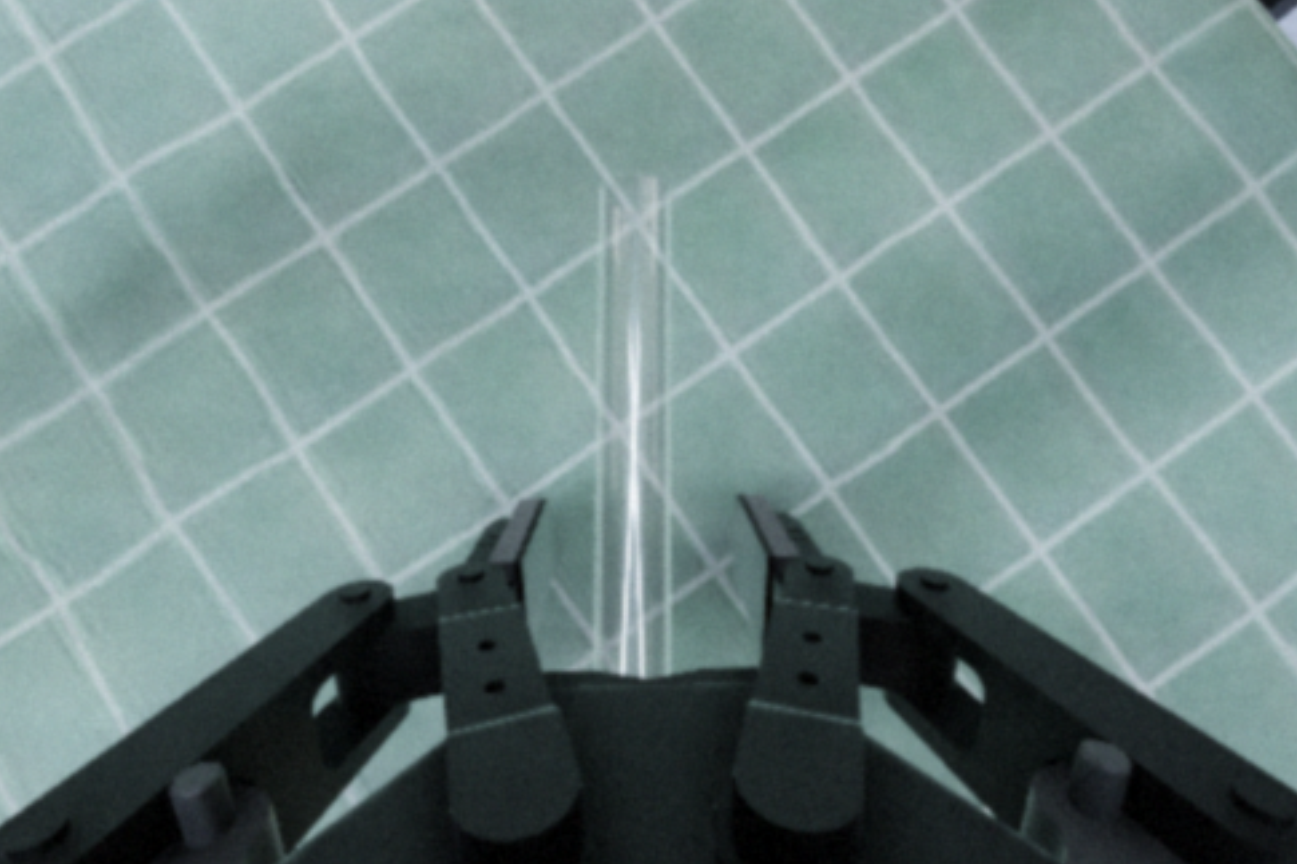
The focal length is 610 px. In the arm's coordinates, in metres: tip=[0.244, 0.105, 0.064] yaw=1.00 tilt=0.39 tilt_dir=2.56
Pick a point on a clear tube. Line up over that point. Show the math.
Clear tube: at (627, 266)
Where the gripper would land: (642, 535)
Offset right in the picture ≈ -0.002 m
Offset up in the picture ≈ 0.069 m
Picture right, in the arm's axes = (cos(yaw), sin(yaw)) = (cos(1.00), sin(1.00)) = (0.540, 0.841)
Picture up, in the arm's axes = (-sin(yaw), cos(yaw)) = (-0.841, 0.540)
Move = offset right × picture right + offset up × picture up = -0.002 × (0.540, 0.841) + 0.069 × (-0.841, 0.540) = (-0.059, 0.036) m
Target = tip + move = (0.244, 0.105) + (-0.059, 0.036) = (0.185, 0.141) m
Length of the move = √((-0.059)² + 0.036²) = 0.069 m
Lined up already (within 0.02 m)? 0.069 ≥ 0.02, so no
